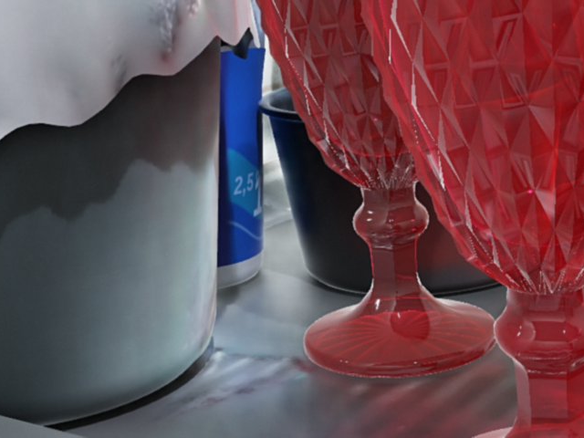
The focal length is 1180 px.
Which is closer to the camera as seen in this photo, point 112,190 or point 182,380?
point 112,190

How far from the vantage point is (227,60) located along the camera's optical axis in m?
0.506

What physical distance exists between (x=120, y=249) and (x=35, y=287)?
0.099 feet

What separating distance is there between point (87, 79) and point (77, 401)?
0.114 meters

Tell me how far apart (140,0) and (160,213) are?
0.076m

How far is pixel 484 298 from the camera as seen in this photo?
0.491 metres

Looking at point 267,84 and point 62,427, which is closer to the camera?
point 62,427

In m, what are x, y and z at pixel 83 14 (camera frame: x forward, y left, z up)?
(0.343, 0.061, 0.060)

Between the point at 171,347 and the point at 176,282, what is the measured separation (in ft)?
0.077

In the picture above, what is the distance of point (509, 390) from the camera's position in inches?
15.64

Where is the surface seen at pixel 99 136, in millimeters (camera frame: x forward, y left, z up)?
(369, 60, 26)

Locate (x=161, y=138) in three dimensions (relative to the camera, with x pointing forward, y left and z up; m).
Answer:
(0.387, 0.043, 0.027)

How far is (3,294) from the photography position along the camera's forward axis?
37.5 cm

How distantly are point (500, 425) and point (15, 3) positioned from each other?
19.5 centimetres

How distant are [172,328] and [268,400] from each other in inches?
1.64

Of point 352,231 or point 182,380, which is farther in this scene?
point 352,231

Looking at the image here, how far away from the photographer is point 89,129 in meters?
0.367

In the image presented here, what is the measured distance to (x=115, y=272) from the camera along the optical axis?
387 millimetres

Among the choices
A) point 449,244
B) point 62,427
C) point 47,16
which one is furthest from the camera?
point 449,244

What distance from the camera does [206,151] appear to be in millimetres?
415

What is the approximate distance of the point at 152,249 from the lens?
1.296 ft

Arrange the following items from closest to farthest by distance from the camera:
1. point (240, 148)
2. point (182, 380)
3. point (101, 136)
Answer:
point (101, 136)
point (182, 380)
point (240, 148)

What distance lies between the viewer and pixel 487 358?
0.427 m
